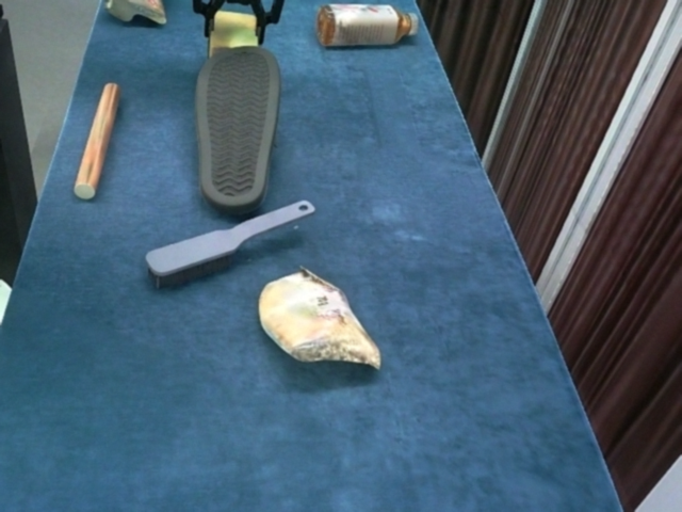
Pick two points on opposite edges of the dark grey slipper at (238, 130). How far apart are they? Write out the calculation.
Real size: about 10.3 cm
Endpoints: (196, 130), (276, 130)
Size in the image = 276 - 196 = 80 px
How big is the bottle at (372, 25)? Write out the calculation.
Real size: about 16.9 cm
Endpoints: (316, 25), (411, 25)
Size in the image = 411 - 316 = 95 px
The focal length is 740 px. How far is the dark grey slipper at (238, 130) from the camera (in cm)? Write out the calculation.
Depth = focal length * real size / size in the image = 740 * 10.3 / 80 = 95.3 cm
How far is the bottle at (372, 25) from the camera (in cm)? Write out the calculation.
Depth = focal length * real size / size in the image = 740 * 16.9 / 95 = 131.6 cm
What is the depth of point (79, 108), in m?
1.04
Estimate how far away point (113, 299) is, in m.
0.79
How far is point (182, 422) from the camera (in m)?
0.69
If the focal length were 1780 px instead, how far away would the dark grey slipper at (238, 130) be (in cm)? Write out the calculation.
Depth = focal length * real size / size in the image = 1780 * 10.3 / 80 = 229.2 cm
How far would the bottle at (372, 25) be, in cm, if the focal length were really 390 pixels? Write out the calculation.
Depth = focal length * real size / size in the image = 390 * 16.9 / 95 = 69.4 cm
